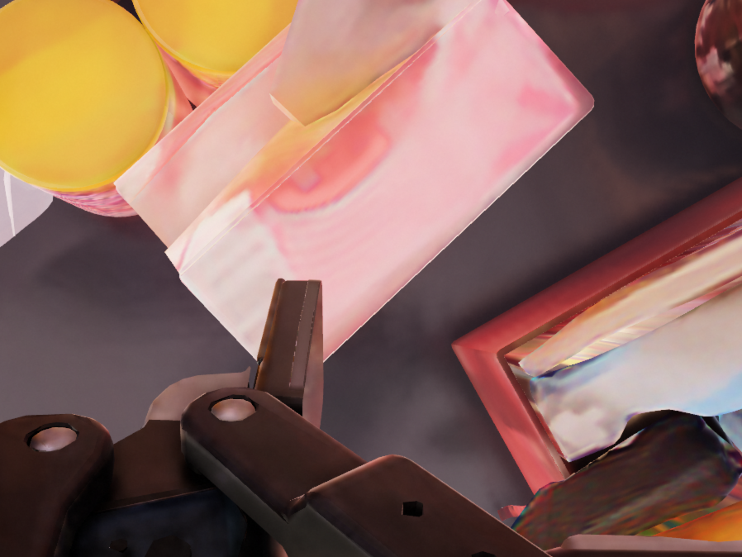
Q: How far off is the surface at (467, 83) from whoever took this picture?
[A] 11.6 centimeters
[B] 24.4 centimeters
A: B
Q: The surface at (318, 106) within 5 centimeters of the fingers' ends?
[A] Yes
[B] No
A: B
Q: Which way should you move, and how far in each direction, so you point directly at the surface at (467, 83)?
A: left by 1.6 centimeters, then up by 1.7 centimeters
Q: my fingertips and the surface at (103, 156): how far apart?
[A] 48.9 centimeters
[B] 21.4 centimeters
[C] 32.3 centimeters
A: B
